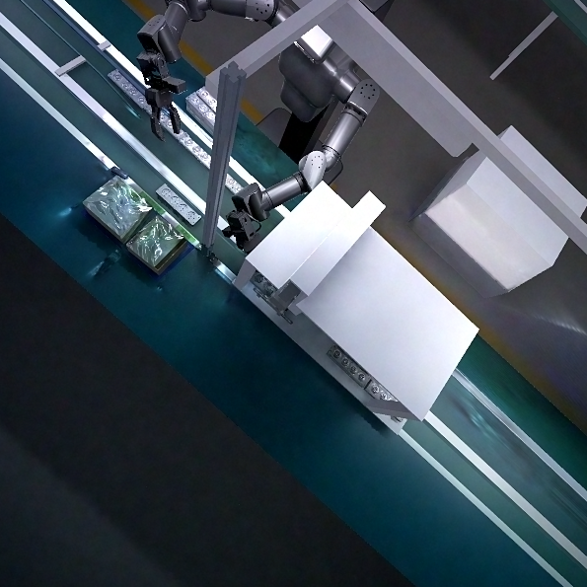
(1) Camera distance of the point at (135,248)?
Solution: I'd say 4.5 ft.
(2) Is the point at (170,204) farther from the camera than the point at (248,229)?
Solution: yes
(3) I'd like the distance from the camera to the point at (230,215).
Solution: The depth is 4.3 ft.
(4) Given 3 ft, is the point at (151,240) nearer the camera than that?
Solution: no
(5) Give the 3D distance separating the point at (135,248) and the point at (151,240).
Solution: Estimated: 0.2 ft.
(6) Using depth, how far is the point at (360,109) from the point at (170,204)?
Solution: Looks like 2.7 ft.
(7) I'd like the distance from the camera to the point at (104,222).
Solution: Close to 4.4 ft.
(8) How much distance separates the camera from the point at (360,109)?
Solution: Somewhere near 4.2 ft.
